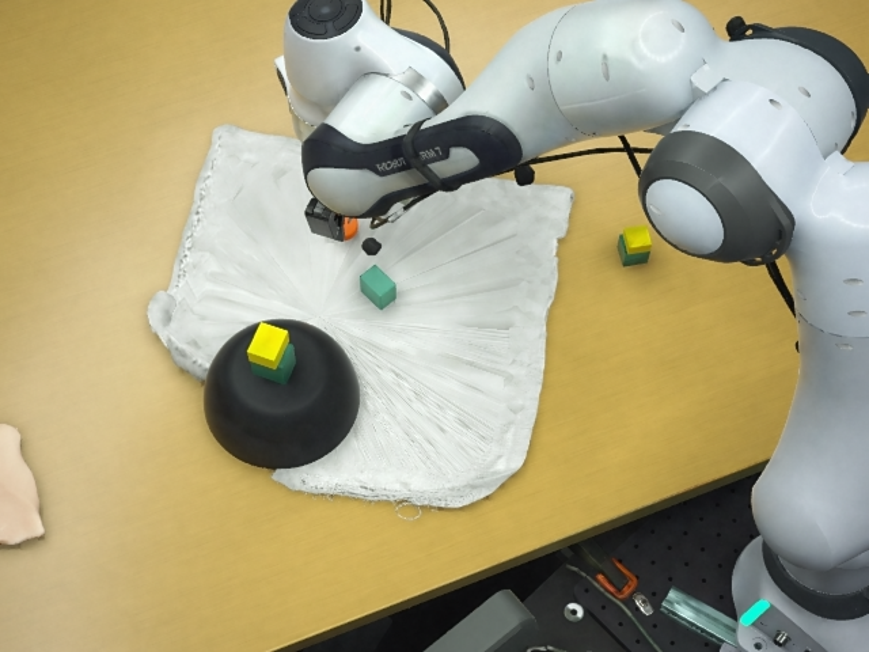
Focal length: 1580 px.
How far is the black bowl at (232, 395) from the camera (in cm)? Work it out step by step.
Physical size ≈ 16.3 cm
Edges: (203, 393), (359, 393)
Size in the image = 359 - 203 = 156 px
Distance = focal length * physical size / size in the image = 1580 * 16.3 / 156 = 165.1 cm
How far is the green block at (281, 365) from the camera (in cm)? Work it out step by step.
Physical size ≈ 3.9 cm
Edges: (261, 376), (295, 359)
Size in the image = sqrt((295 - 261)^2 + (376 - 359)^2) = 38 px
Distance = focal length * physical size / size in the image = 1580 * 3.9 / 38 = 162.2 cm
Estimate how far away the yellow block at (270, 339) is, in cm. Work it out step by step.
Physical size ≈ 4.0 cm
Edges: (260, 363), (276, 327)
Size in the image = sqrt((276 - 260)^2 + (363 - 327)^2) = 39 px
Distance = focal length * physical size / size in the image = 1580 * 4.0 / 39 = 162.1 cm
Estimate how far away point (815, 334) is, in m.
1.235
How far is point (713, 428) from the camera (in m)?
1.687
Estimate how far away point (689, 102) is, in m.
1.208
